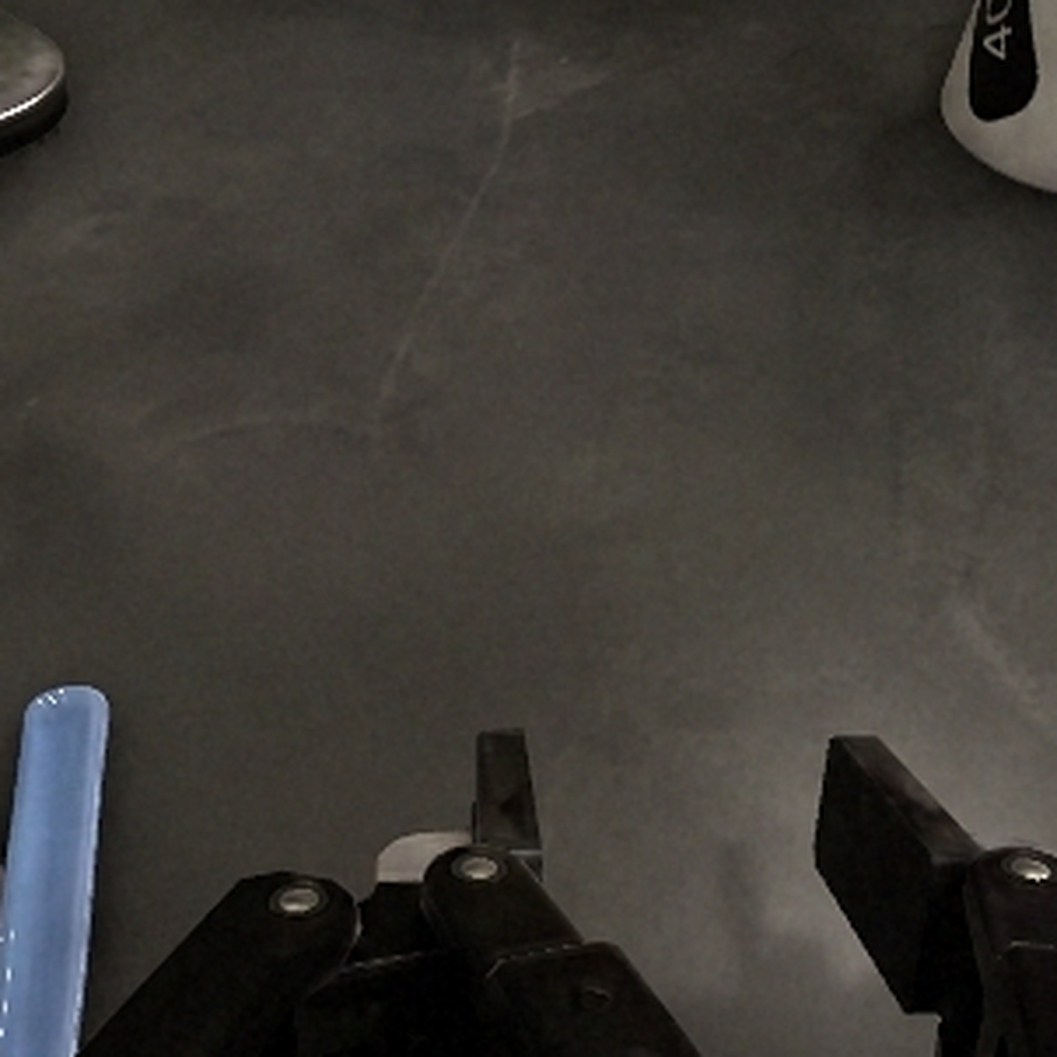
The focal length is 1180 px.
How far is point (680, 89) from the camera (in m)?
0.392
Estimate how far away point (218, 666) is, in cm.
25.8
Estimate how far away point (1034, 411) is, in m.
0.310
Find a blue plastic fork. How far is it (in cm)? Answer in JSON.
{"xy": [47, 964], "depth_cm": 21.3}
